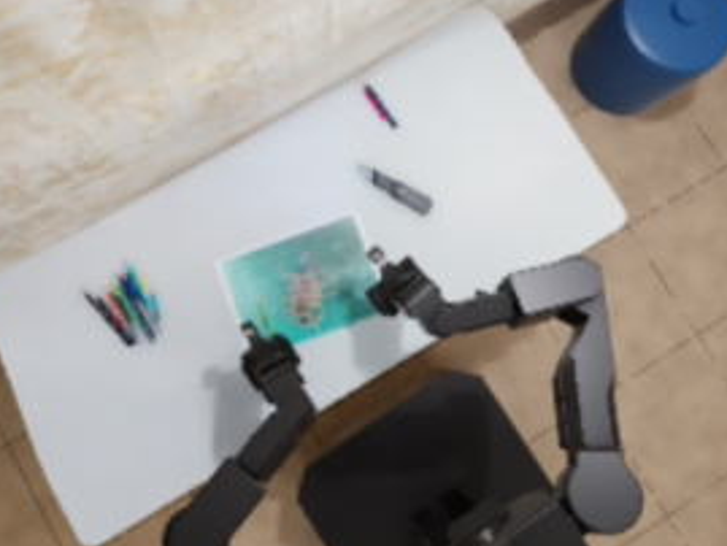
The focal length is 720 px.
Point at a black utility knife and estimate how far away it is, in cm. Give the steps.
Pixel: (404, 193)
Opposite edges: (357, 168), (429, 208)
Size in the image = √((429 − 357)² + (208 − 168)²) = 82 px
True size ≈ 17.8 cm
Distance = focal length × true size ÷ size in the image = 720 × 17.8 ÷ 82 = 156.3 cm
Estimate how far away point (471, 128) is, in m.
1.593
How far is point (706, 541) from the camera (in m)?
2.190
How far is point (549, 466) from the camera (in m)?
2.206
